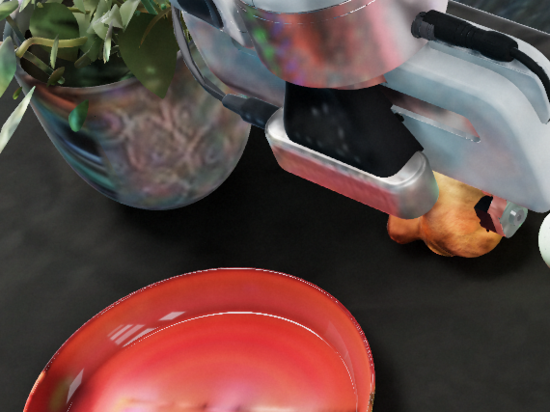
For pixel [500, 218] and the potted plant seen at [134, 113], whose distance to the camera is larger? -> Of pixel [500, 218] and the potted plant seen at [134, 113], the one with the larger depth is the potted plant seen at [134, 113].
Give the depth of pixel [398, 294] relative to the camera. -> Judging by eye, pixel [398, 294] is 130.1 centimeters from the camera.
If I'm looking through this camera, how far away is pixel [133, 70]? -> The camera is separated from pixel [133, 70] by 125.4 centimeters.
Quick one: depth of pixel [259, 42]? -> The picture puts pixel [259, 42] at a depth of 99.8 centimeters.
